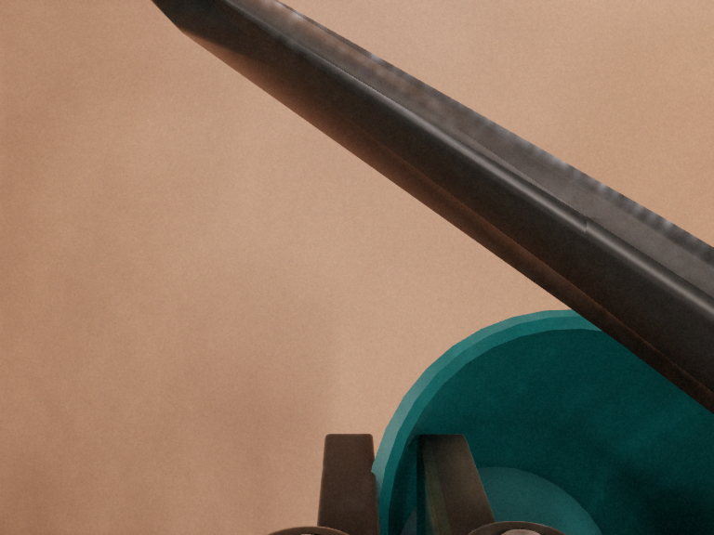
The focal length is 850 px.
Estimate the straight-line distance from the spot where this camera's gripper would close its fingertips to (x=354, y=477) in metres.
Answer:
0.02

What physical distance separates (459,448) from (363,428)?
0.25 metres

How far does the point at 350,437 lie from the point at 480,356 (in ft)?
0.07

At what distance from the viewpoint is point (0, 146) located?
394 mm

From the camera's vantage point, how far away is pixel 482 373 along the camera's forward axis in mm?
124

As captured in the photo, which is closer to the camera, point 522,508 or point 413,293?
point 522,508

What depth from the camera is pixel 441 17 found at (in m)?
0.50

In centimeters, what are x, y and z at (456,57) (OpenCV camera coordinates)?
(5.6, -11.9, 48.3)

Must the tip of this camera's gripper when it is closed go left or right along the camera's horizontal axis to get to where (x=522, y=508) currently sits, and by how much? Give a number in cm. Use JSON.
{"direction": "right", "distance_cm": 2.4}

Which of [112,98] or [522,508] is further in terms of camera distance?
[112,98]

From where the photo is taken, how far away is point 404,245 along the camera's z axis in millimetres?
409

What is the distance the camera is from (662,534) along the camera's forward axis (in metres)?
0.14

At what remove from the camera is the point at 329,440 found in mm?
117

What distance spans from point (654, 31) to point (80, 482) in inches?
16.59

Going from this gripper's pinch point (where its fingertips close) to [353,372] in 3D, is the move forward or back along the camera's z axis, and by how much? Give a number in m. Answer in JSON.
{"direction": "forward", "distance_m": 0.246}

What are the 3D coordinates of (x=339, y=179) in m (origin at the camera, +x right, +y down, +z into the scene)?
(-0.008, -0.043, 0.422)

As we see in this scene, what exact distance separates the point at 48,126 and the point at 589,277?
1.347 ft

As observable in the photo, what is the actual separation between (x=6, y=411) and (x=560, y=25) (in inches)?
14.78

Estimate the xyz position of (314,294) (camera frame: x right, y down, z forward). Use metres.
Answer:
(-0.019, 0.012, 0.386)

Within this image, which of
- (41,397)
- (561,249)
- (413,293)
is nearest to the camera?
(561,249)

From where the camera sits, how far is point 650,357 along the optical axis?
30 mm

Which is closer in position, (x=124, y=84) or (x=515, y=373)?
(x=515, y=373)

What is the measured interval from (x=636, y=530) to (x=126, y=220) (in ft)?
0.96

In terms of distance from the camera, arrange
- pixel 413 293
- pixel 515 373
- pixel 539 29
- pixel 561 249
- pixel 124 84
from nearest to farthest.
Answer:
pixel 561 249, pixel 515 373, pixel 413 293, pixel 124 84, pixel 539 29

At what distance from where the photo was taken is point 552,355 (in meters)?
0.13

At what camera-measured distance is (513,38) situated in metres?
0.50

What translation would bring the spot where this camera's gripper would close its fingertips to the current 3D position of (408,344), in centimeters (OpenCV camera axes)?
(1.8, 0.0, 25.8)
